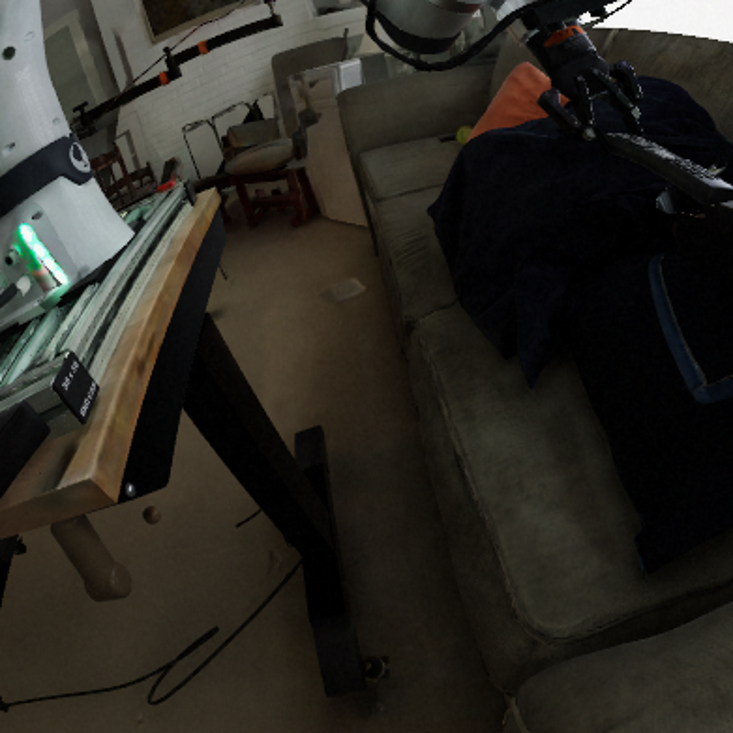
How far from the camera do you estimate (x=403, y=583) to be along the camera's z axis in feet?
2.752

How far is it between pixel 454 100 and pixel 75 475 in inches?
65.53

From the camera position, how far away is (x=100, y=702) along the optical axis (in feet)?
2.451

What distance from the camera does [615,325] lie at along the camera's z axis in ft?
1.404

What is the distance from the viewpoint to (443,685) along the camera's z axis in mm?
664

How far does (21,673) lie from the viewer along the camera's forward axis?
2.702 feet

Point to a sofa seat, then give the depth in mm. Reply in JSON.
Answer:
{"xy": [385, 165], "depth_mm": 1366}

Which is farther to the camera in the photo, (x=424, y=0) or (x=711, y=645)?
(x=424, y=0)

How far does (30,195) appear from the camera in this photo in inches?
13.49

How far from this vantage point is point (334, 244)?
2126 millimetres

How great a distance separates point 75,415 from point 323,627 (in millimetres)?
605

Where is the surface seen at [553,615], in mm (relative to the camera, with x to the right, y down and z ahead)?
(148, 198, 308)

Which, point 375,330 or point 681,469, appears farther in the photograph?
point 375,330

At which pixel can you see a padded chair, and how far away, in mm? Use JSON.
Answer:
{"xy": [280, 156], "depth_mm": 2131}

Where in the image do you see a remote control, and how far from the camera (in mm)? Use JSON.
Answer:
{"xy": [653, 156], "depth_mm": 394}

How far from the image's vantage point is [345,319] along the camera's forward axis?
160.2 cm

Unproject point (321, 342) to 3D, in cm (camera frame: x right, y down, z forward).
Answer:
(-15.0, -8.2, 153.6)

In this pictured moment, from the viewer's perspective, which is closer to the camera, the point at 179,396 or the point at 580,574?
the point at 580,574

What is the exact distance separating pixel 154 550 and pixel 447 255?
1002 mm

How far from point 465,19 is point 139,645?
1308mm
